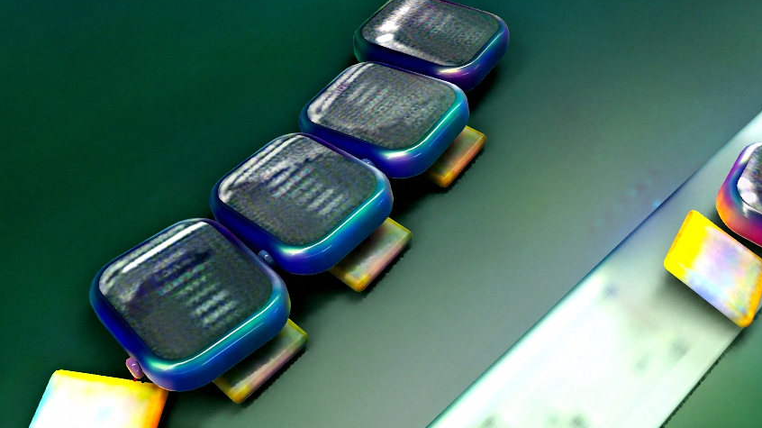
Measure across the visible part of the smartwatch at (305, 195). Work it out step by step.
Actual size ≈ 4.1 cm
Endpoints: (249, 246), (352, 155)
Size in the image = √((352 - 249)² + (246 - 155)²) = 137 px
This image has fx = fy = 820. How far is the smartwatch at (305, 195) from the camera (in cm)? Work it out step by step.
Distance from the camera = focal length · actual size / size in the image = 820 · 4.1 / 137 = 24.5 cm
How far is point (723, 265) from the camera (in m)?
0.24
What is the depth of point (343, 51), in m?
0.30
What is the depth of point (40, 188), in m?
0.26
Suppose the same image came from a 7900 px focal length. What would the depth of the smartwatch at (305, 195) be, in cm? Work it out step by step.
Distance from the camera = focal length · actual size / size in the image = 7900 · 4.1 / 137 = 236.4 cm
